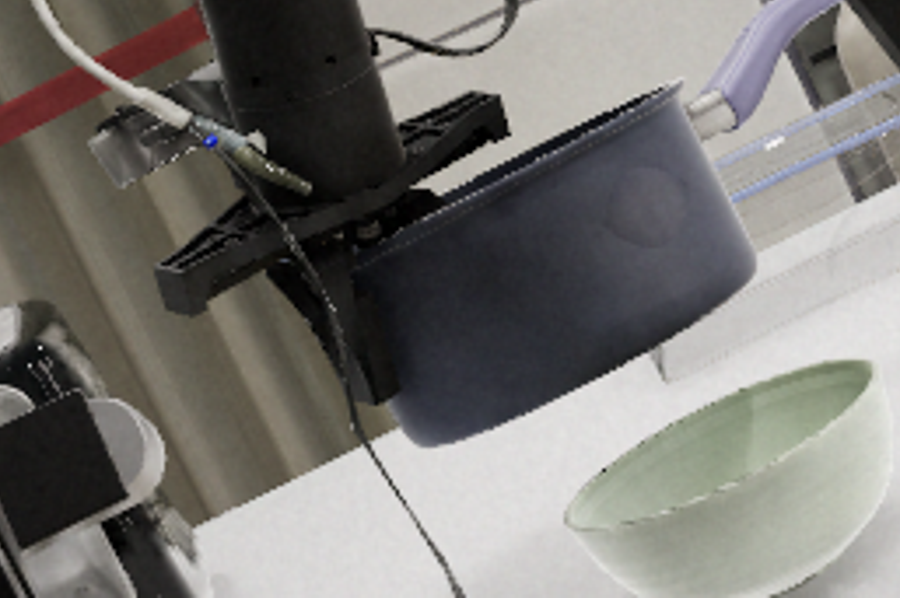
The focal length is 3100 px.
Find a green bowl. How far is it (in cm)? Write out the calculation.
Pixel: (684, 512)
Opposite edges: (604, 569), (892, 425)
Size in pixels = √((892 − 604)² + (569 − 425)²) = 322 px
Physical size ≈ 11.8 cm
Distance = focal length × physical size / size in pixels = 3100 × 11.8 / 322 = 113.6 cm
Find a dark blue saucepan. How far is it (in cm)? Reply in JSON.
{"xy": [537, 271], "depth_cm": 115.9}
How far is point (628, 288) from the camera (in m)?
1.168
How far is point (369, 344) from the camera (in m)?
1.175
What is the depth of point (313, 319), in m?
1.178
